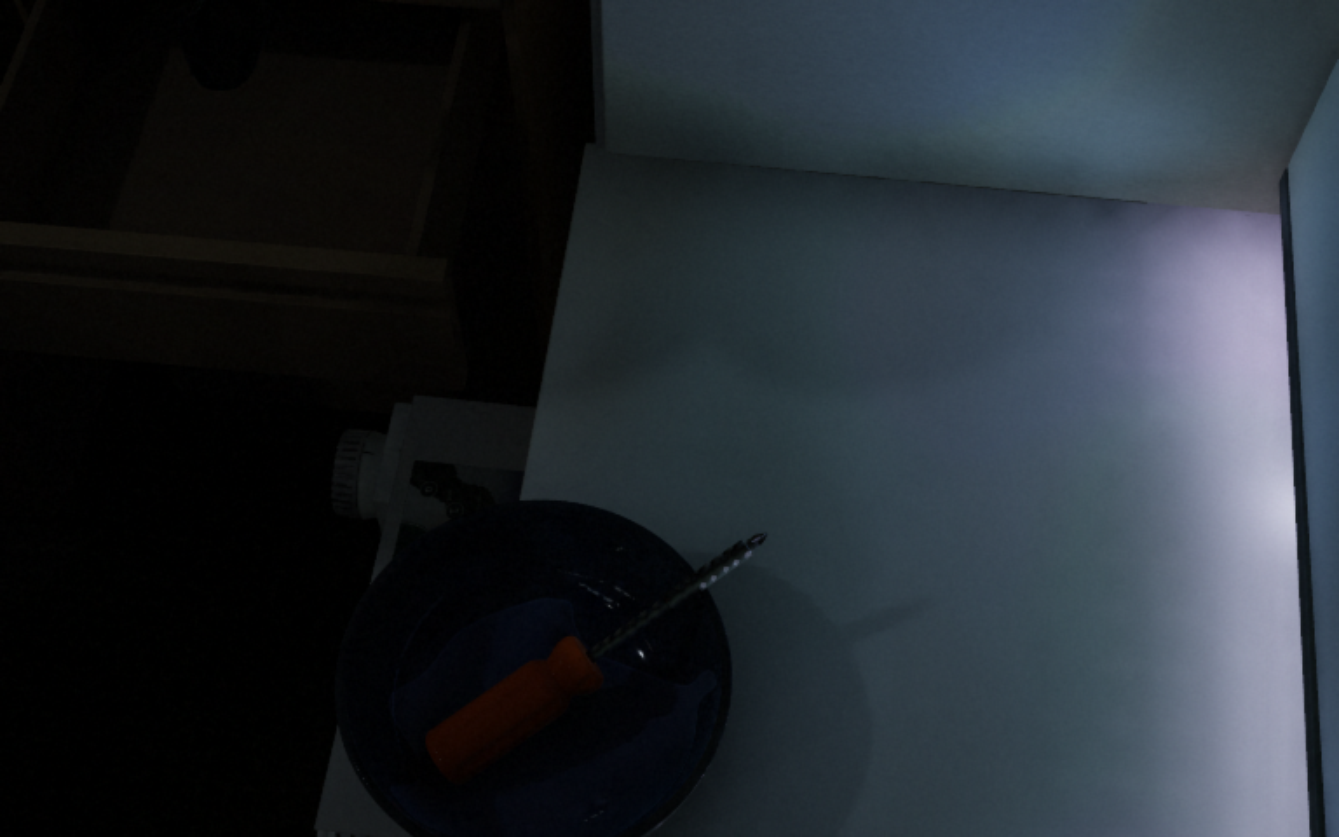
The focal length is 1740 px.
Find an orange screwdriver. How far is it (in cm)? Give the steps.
Location: (464, 747)
Opposite edges: (436, 764), (766, 533)
Span in pixels = sqrt((766 - 436)^2 + (764 - 533)^2) = 403 px
Real span: about 19.0 cm
Distance = focal length * real span / span in pixels = 1740 * 19.0 / 403 = 82.0 cm
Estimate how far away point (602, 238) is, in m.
1.033
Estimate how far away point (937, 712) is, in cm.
87.7
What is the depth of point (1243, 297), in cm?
101.5
